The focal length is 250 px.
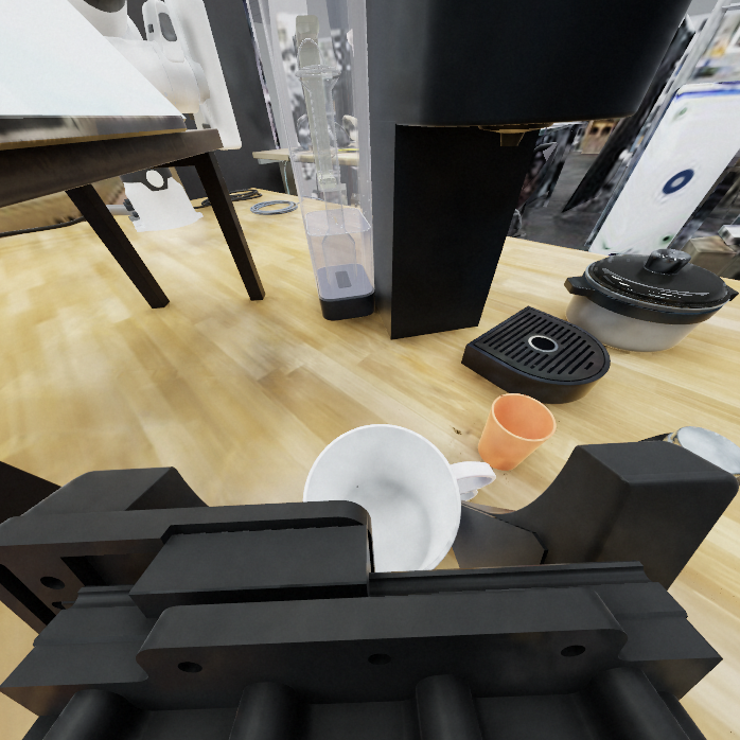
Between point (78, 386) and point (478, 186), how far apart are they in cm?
47.2

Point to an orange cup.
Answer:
(523, 432)

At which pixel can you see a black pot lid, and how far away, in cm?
(647,278), 26.9 cm

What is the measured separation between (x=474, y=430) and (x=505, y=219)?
0.206 metres

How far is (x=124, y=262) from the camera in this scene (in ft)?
1.217

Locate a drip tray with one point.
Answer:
(514, 359)

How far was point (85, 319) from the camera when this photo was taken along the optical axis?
0.406 meters

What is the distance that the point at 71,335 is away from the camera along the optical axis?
1.228 ft

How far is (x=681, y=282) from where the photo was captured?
0.259 meters

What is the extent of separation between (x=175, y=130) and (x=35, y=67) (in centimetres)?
7.0

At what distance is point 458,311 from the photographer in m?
0.317

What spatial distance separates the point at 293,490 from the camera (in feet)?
0.640

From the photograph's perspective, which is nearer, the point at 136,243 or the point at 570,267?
the point at 570,267

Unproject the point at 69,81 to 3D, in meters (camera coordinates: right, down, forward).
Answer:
(-0.209, -0.199, 0.193)

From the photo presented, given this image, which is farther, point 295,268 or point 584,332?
point 295,268

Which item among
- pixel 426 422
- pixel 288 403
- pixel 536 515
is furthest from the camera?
pixel 288 403

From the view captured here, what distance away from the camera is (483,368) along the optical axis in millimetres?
267

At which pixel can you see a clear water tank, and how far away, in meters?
[340, 234], 0.295 meters

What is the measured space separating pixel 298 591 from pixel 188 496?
39 millimetres

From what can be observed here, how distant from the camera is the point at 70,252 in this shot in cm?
64.5

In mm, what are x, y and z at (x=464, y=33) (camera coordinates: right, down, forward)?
(41, -143, 119)

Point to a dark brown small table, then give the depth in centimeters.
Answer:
[45, 175], 12.8 centimeters
